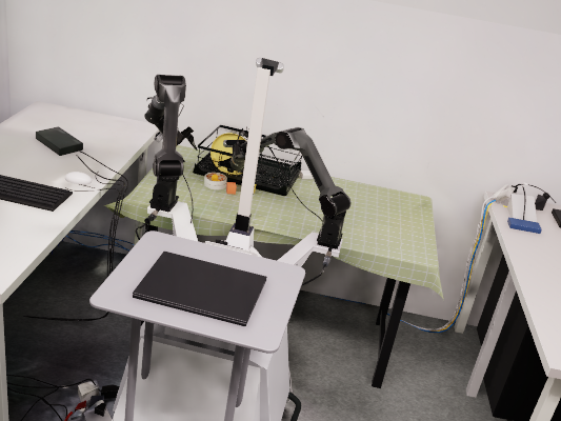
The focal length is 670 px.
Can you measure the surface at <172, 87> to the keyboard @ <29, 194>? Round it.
Roughly 0.6m
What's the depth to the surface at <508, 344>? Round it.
Roughly 2.7m
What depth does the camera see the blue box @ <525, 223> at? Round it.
Roughly 2.7m
